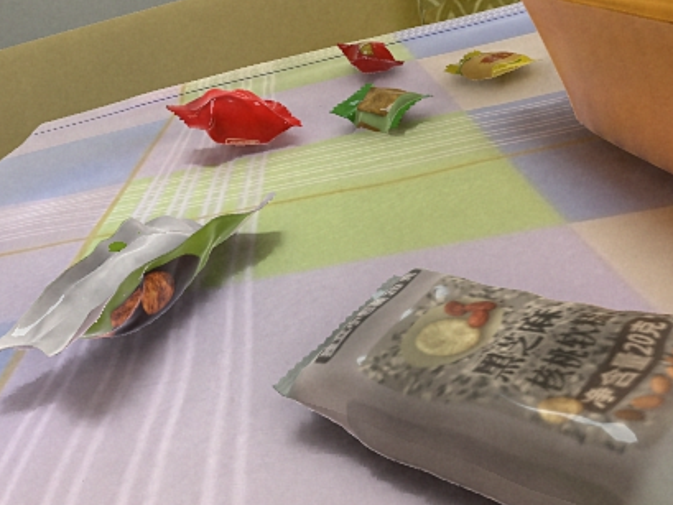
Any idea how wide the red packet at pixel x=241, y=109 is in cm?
2.7

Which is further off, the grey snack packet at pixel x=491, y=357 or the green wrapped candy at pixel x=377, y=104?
green wrapped candy

